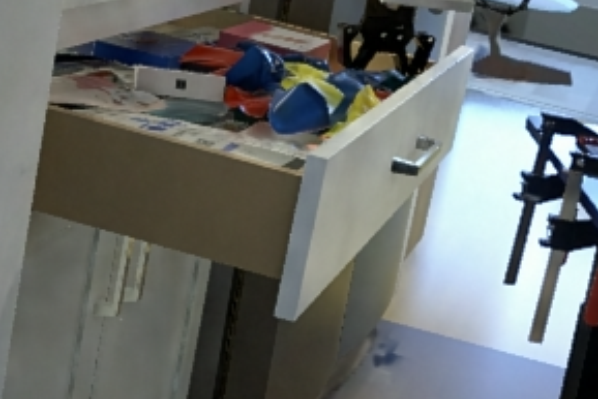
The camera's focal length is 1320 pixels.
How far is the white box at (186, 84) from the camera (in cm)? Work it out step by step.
Actual size ≈ 9.8 cm
Opposite edges: (134, 78), (223, 89)
Size in pixels = sqrt((223 - 134)^2 + (89 - 78)^2) = 90 px
Depth = focal length * actual size / size in pixels = 1320 * 9.8 / 90 = 143.7 cm
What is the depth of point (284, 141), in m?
1.414
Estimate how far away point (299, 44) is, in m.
1.842
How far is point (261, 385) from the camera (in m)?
2.123
